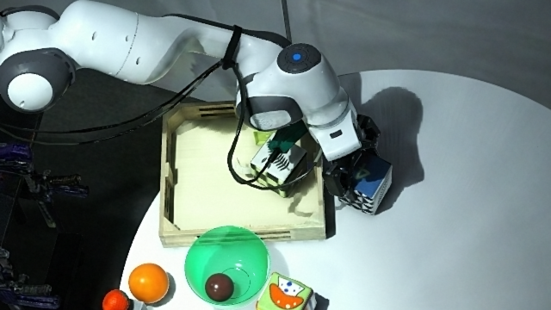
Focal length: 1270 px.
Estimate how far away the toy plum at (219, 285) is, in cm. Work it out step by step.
True span ≈ 5.1 cm
Opposite edges: (219, 273), (219, 302)
Span in pixels = 302 − 273 = 29 px
Distance from the camera = focal length × true span / span in pixels = 1270 × 5.1 / 29 = 223.3 cm
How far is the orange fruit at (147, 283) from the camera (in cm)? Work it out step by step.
True span ≈ 7.1 cm
Opposite edges: (134, 297), (163, 268)
Span in pixels = √((163 − 134)² + (297 − 268)²) = 41 px
Distance from the camera = focal length × true span / span in pixels = 1270 × 7.1 / 41 = 219.9 cm
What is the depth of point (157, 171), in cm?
329.4
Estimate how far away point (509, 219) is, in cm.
231.5
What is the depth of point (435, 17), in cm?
265.1
